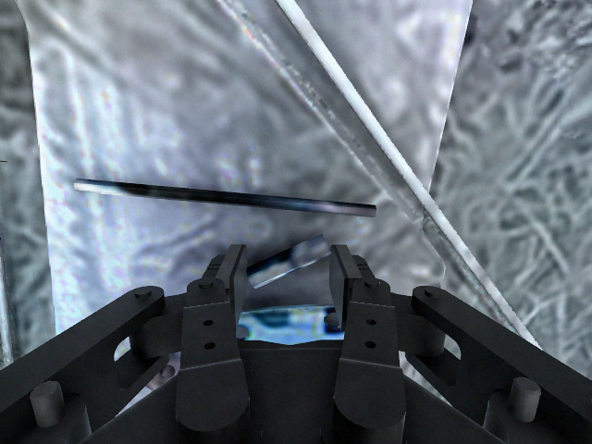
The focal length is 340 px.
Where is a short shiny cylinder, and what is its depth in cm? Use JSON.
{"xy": [300, 258], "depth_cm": 15.2}
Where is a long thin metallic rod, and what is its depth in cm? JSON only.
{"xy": [80, 188], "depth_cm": 14.6}
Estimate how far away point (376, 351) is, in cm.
7.3
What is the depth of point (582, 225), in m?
0.195
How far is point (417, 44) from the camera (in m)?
0.138
